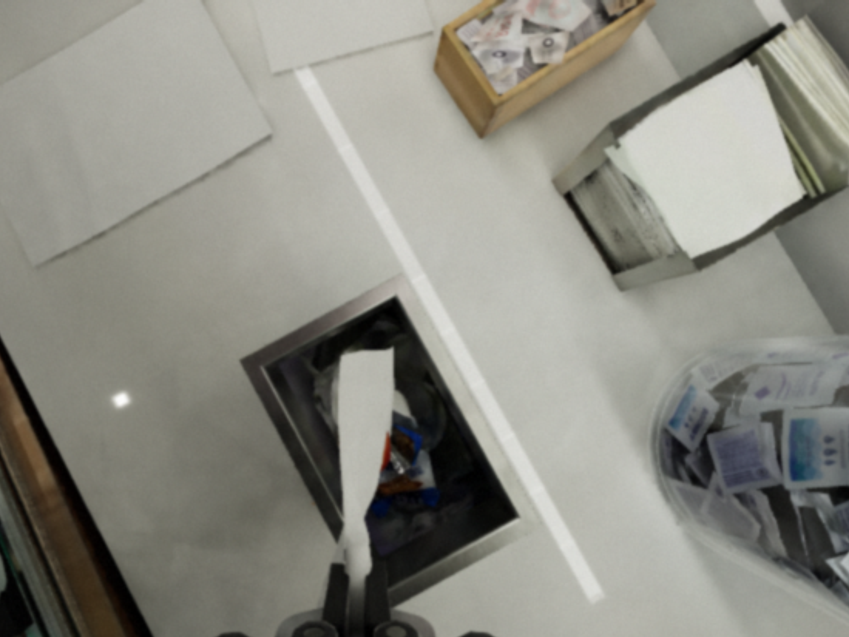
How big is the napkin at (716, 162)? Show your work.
True size: about 12.0 cm
Edge pixels: (675, 100), (759, 226)
Size in the image = sqrt((759 - 675)^2 + (226 - 100)^2) = 151 px
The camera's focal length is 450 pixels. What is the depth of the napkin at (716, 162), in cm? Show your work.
Depth = focal length * true size / size in the image = 450 * 12.0 / 151 = 35.8 cm
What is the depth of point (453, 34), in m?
0.413
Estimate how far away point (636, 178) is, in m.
0.361
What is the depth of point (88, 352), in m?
0.461
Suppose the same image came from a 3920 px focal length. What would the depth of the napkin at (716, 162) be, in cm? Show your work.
Depth = focal length * true size / size in the image = 3920 * 12.0 / 151 = 311.5 cm
